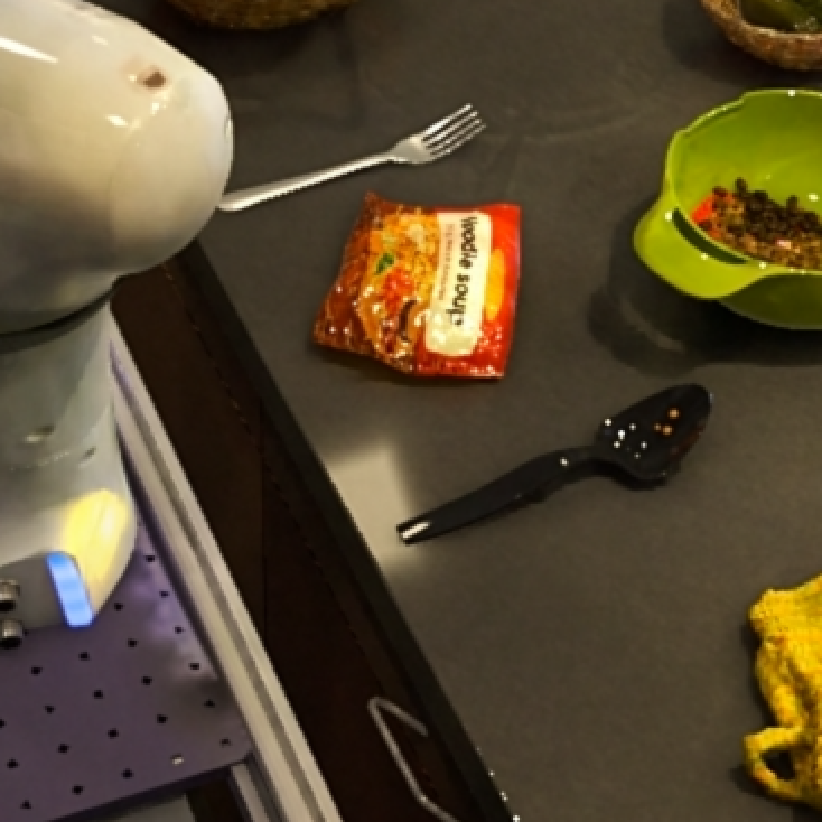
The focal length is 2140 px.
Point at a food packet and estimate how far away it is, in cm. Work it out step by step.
Pixel: (395, 299)
Edge pixels: (338, 277), (517, 295)
Size in pixels = sqrt((517 - 338)^2 + (295 - 277)^2) = 180 px
Actual size: about 11.6 cm
Depth = focal length * actual size / size in pixels = 2140 * 11.6 / 180 = 137.9 cm
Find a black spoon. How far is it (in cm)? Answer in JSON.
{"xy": [673, 426], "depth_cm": 132.3}
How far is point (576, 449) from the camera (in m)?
1.29
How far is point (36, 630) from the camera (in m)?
1.12
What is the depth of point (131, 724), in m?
1.09
